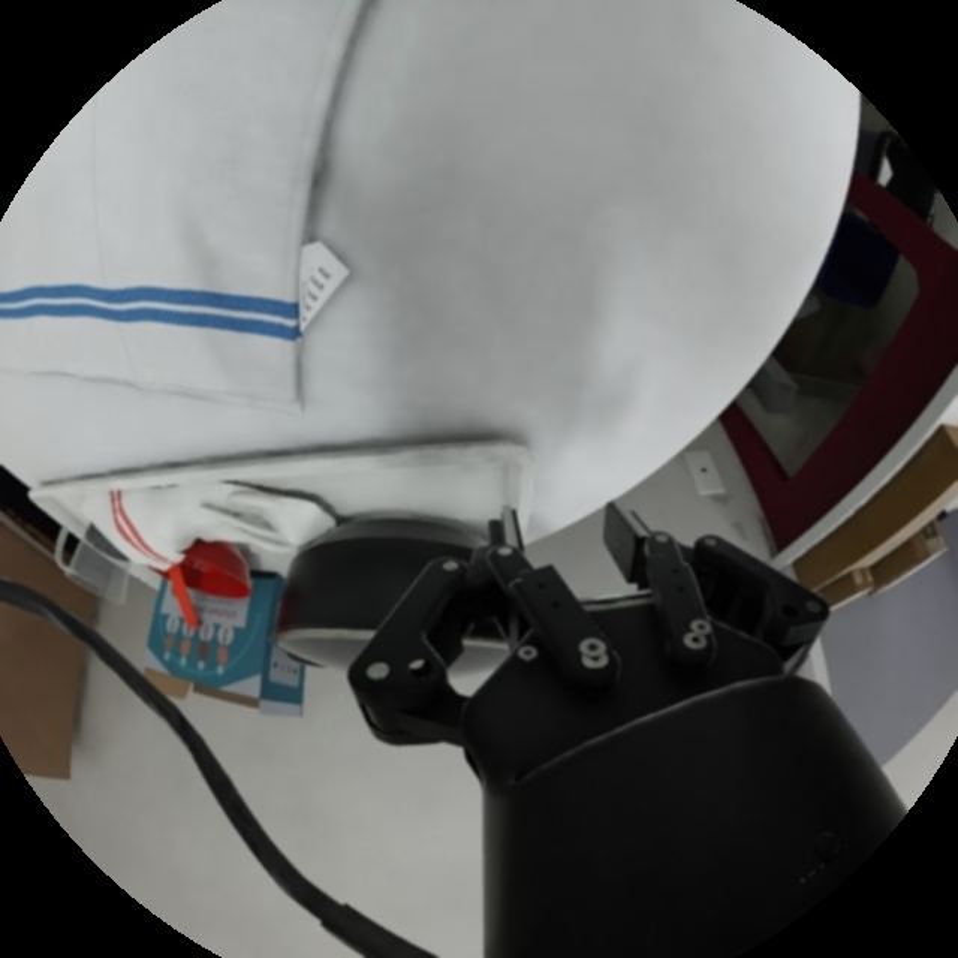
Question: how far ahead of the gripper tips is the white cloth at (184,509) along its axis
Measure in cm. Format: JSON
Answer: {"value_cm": 8.3}

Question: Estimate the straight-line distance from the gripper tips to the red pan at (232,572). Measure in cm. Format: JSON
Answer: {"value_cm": 34.9}

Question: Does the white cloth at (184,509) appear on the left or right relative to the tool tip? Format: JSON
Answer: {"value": "left"}

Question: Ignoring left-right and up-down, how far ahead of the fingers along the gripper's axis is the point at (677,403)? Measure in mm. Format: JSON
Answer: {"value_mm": 73}

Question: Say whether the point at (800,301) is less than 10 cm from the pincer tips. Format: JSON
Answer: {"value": false}

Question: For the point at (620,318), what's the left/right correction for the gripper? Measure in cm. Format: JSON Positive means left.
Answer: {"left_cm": -3.6}

